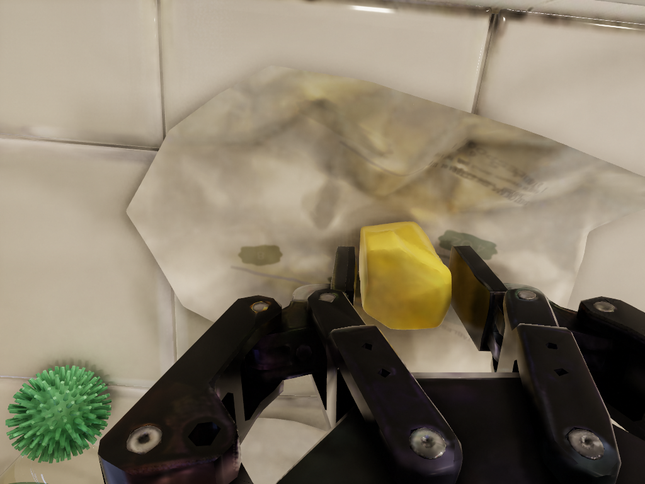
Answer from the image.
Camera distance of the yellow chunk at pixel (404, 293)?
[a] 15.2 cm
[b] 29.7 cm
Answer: a
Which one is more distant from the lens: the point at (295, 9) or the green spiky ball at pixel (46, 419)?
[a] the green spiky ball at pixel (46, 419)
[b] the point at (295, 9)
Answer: a
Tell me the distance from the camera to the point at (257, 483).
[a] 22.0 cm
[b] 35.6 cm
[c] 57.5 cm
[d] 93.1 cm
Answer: a
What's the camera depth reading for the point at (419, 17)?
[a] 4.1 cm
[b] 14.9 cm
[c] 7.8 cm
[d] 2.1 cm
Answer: b
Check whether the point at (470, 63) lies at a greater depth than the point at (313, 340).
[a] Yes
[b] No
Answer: a
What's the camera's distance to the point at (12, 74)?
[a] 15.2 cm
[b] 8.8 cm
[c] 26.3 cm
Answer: a
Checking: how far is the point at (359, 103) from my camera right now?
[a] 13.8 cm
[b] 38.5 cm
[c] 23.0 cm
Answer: a
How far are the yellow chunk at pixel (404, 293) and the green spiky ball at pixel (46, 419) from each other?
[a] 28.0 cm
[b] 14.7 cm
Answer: b
